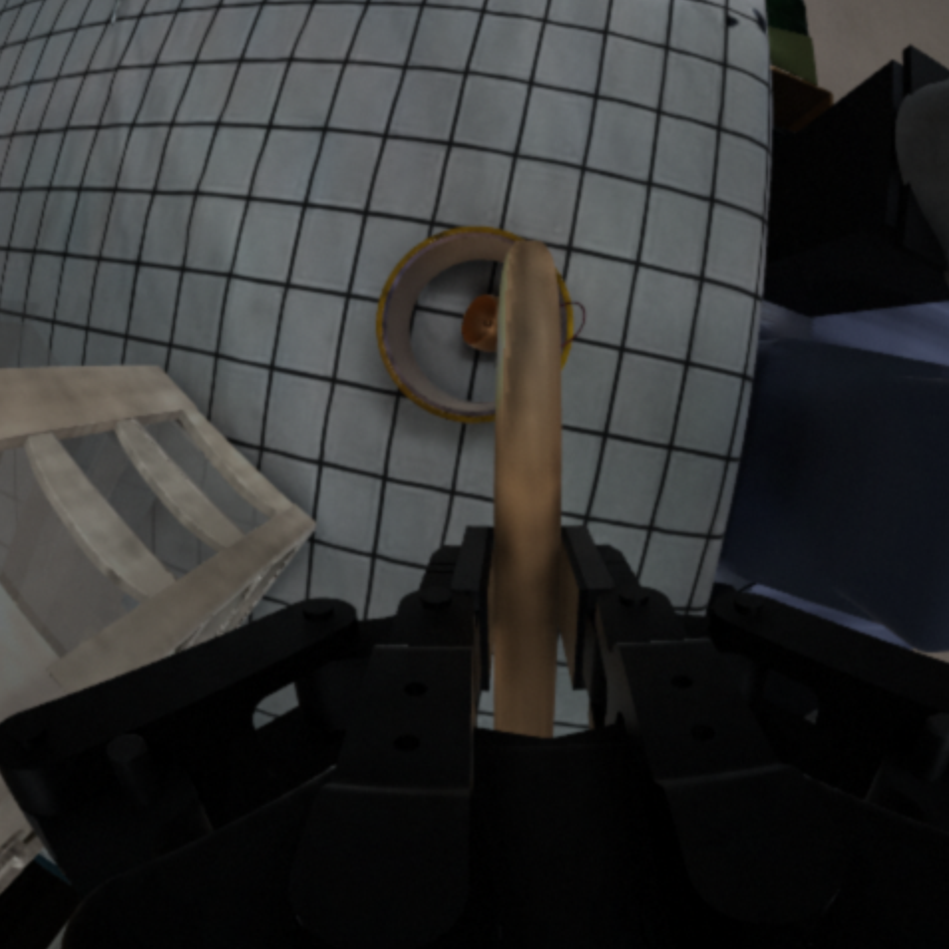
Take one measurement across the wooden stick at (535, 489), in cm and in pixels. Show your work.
Physical span ≈ 1.4 cm
Edge pixels: (493, 489), (560, 489)
Span in pixels = 560 − 493 = 67 px
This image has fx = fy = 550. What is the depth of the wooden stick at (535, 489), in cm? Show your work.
Depth = focal length × physical span / span in pixels = 550 × 1.4 / 67 = 11.5 cm
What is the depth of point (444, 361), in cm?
29.5
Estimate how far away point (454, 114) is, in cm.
28.4
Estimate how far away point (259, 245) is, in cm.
29.1
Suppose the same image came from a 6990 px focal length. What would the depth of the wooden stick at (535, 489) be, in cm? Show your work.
Depth = focal length × physical span / span in pixels = 6990 × 1.4 / 67 = 146.1 cm
